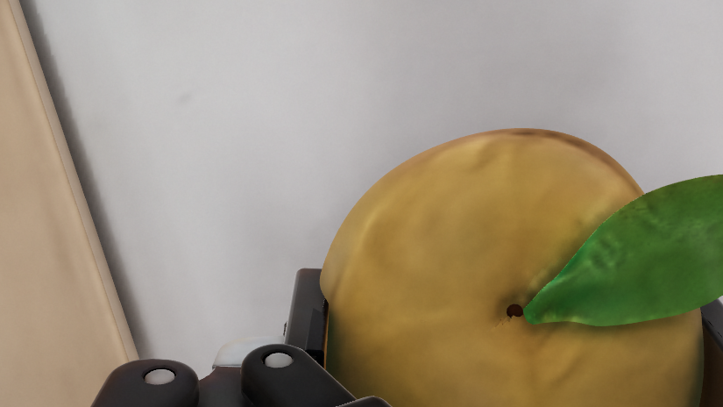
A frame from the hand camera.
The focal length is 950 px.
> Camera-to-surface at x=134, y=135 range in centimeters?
28.0 cm
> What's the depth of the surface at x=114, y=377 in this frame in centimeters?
14.6 cm
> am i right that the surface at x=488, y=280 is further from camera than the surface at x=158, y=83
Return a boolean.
false
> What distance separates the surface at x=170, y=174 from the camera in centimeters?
27.8 cm
